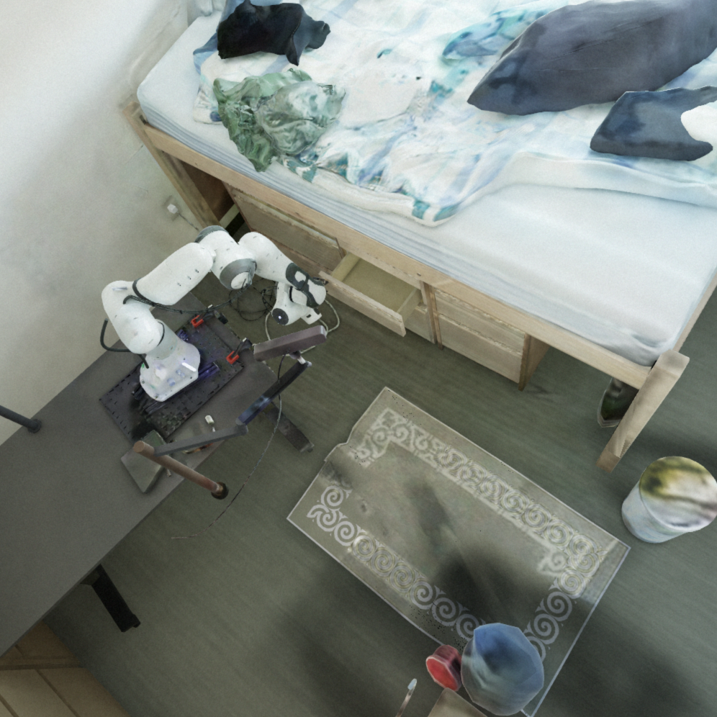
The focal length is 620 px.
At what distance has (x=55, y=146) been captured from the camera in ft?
7.414

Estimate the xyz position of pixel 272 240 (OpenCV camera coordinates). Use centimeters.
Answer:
(-41.4, -56.6, 297.9)

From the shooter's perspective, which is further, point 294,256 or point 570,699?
point 294,256

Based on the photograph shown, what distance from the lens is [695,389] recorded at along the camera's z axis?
2.515m

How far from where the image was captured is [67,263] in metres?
2.528

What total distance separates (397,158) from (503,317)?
57.7cm

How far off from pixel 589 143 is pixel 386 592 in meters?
1.722

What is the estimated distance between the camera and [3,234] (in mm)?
2248

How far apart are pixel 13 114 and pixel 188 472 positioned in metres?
1.384

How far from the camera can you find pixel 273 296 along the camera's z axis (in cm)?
306.4

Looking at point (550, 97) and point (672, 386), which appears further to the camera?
point (550, 97)

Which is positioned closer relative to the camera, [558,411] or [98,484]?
[98,484]

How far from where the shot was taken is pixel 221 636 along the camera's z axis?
242.6 cm

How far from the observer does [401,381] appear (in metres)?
2.756

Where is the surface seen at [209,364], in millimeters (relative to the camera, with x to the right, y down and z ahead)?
(-505, 21, 2102)

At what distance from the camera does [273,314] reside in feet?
7.226

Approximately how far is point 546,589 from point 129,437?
62.83 inches
